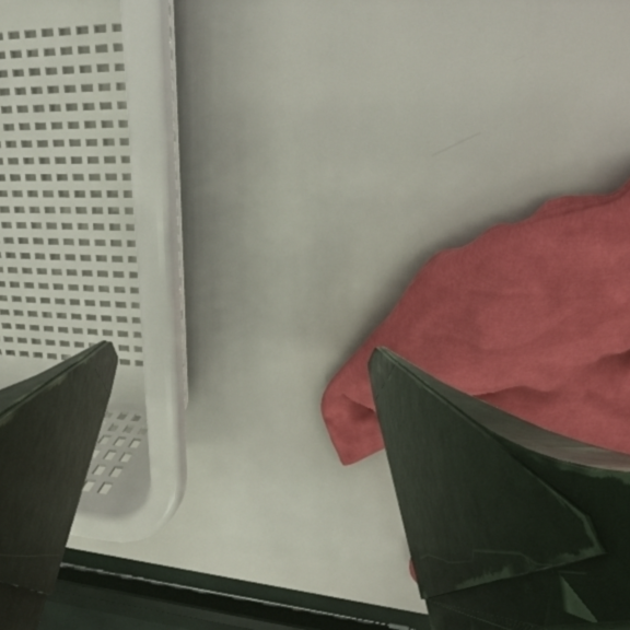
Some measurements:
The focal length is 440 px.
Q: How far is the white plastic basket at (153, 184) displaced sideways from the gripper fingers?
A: 4.0 cm left.
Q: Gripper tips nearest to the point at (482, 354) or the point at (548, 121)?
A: The point at (482, 354).
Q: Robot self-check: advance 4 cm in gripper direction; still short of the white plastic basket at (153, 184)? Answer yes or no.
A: Yes.
